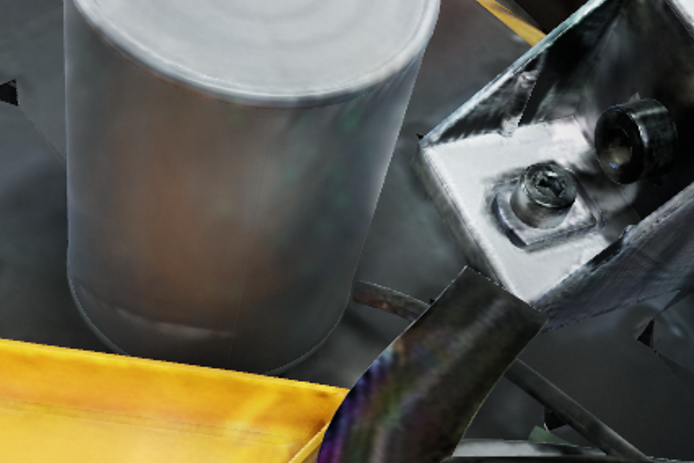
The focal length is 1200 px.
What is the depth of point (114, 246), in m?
0.15
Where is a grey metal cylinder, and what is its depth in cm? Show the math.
Pixel: (271, 36)
Edges: (65, 108), (407, 108)
Size in the image = 407 - 65 = 342 px
True size ≈ 4.1 cm
Distance from the camera = focal length · true size / size in the image = 1200 · 4.1 / 342 = 14.4 cm
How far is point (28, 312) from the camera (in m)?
0.18
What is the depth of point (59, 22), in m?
0.21
